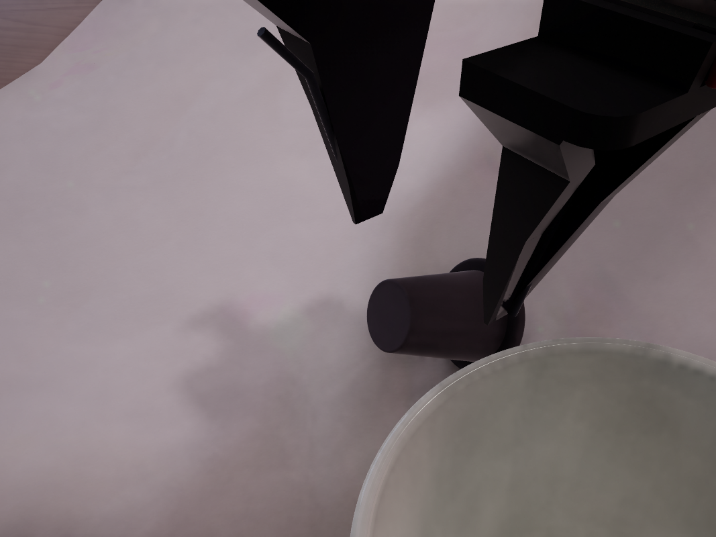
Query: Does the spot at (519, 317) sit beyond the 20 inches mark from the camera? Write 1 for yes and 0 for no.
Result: 0
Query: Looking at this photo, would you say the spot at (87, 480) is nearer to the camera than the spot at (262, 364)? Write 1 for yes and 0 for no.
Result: 1
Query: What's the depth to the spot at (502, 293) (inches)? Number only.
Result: 6.1
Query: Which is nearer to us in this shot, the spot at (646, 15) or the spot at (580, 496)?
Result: spot at (646, 15)
